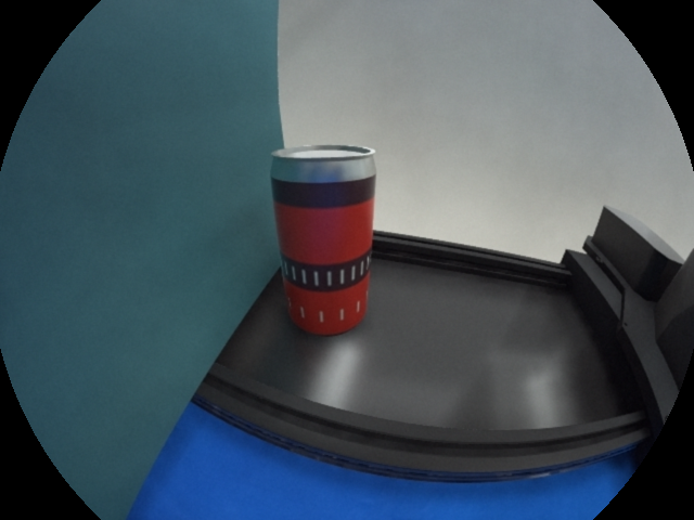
**please estimate depth for the spot at pixel (334,185)**
3.8 inches.

**Work out whether the spot at pixel (444,70) or the spot at pixel (234,135) is the more distant one.**
The spot at pixel (444,70).

**Estimate, in the real 3D scene, the distance from the spot at pixel (232,109) to the spot at pixel (354,333).**
6.4 inches.

**In this picture, how far from the camera is the spot at pixel (232,109)?**
4.9 inches.

**distance from camera to the spot at pixel (172,439)?**
3.1 inches.

**Tell me if the spot at pixel (527,107) is beyond 7.7 inches from the camera.**
Yes.

**What's the z-distance of the spot at pixel (354,333) from the camera?**
6.0 inches.

